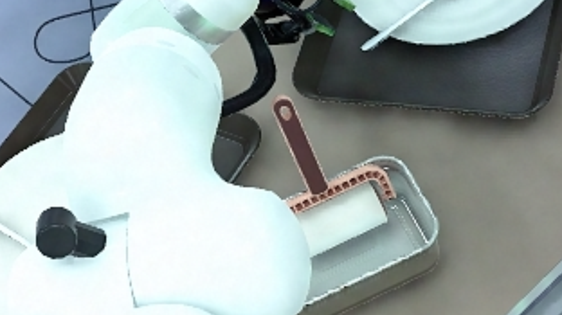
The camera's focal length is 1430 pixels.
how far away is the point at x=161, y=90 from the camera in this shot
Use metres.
1.03

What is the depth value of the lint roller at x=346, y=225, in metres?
1.45

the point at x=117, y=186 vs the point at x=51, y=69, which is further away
point at x=51, y=69

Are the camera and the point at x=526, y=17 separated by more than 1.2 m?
yes

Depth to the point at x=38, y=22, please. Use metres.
3.12

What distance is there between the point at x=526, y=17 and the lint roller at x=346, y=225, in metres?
0.34

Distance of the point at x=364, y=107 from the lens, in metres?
1.58

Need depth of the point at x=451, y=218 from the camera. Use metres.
1.46

